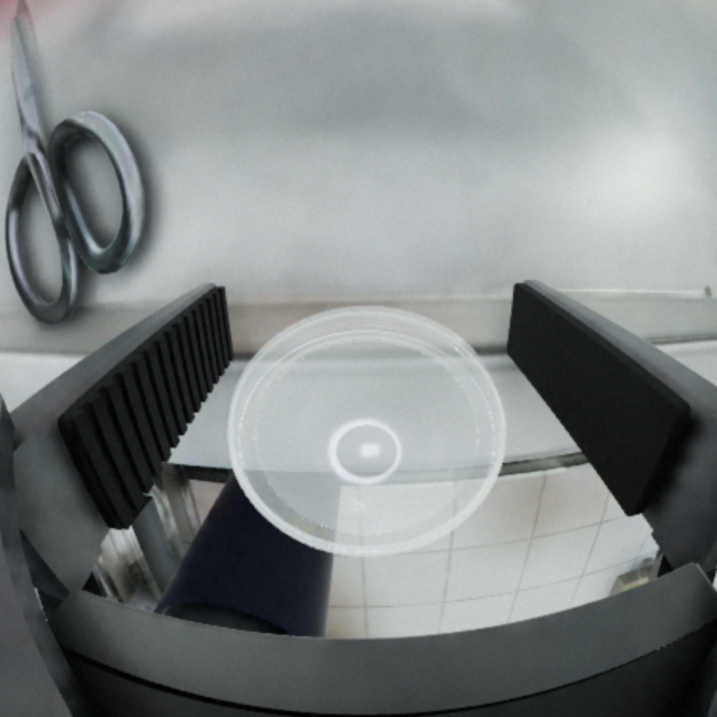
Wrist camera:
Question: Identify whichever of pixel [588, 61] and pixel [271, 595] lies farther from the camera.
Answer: Pixel [271, 595].

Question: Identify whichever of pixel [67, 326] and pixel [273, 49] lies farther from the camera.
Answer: Pixel [67, 326].

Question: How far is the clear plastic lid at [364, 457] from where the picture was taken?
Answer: Roughly 12.1 centimetres.

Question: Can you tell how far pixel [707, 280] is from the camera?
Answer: Roughly 11.7 centimetres.

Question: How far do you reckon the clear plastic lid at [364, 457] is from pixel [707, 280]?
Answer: Roughly 16.3 centimetres.

